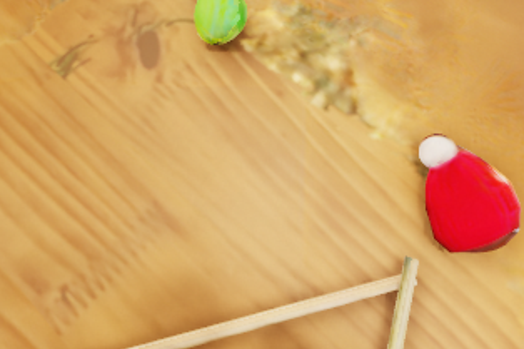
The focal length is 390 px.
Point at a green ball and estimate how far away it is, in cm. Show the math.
Location: (222, 12)
Edge pixels: (193, 15), (246, 15)
Size in the image = 246 − 193 = 53 px
True size ≈ 2.5 cm
Depth = focal length × true size ÷ size in the image = 390 × 2.5 ÷ 53 = 18.4 cm
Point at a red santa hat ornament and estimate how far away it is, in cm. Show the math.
Location: (464, 211)
Edge pixels: (465, 148), (478, 251)
Size in the image = √((478 − 465)² + (251 − 148)²) = 104 px
True size ≈ 4.2 cm
Depth = focal length × true size ÷ size in the image = 390 × 4.2 ÷ 104 = 15.8 cm
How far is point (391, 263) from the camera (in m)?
0.163
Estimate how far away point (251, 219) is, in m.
0.169
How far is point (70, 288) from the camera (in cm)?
16.0
